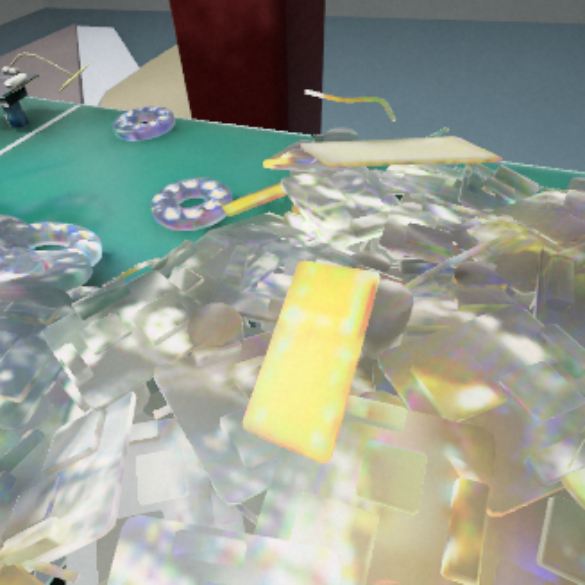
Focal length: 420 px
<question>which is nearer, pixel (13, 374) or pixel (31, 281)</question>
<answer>pixel (13, 374)</answer>
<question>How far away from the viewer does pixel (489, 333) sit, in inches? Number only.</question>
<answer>3.9</answer>
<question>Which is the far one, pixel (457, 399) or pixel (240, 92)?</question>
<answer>pixel (240, 92)</answer>
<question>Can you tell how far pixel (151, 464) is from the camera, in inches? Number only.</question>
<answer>3.5</answer>
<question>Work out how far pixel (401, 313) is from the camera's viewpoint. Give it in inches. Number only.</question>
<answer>4.0</answer>
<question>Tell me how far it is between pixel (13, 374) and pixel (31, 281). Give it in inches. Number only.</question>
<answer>1.5</answer>
